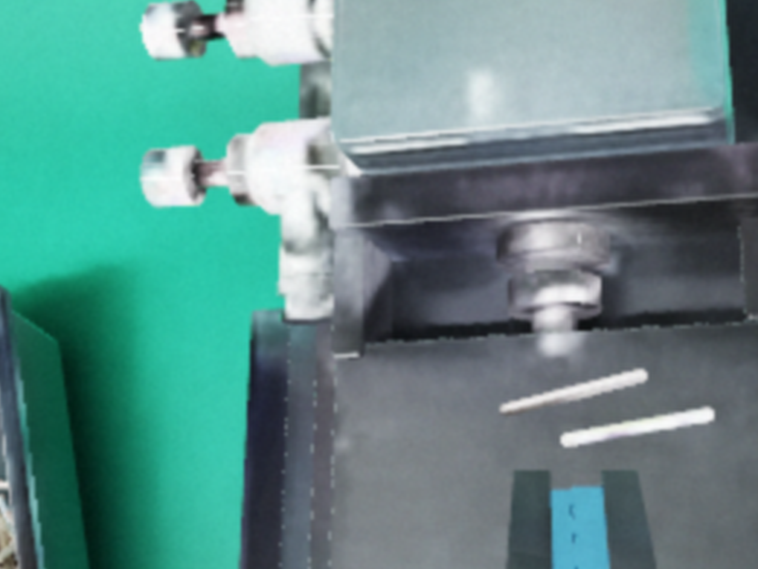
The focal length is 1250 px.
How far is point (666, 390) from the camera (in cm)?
20.7
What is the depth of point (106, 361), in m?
0.367
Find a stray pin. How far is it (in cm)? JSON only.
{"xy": [541, 399], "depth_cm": 20.7}
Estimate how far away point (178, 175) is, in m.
0.241
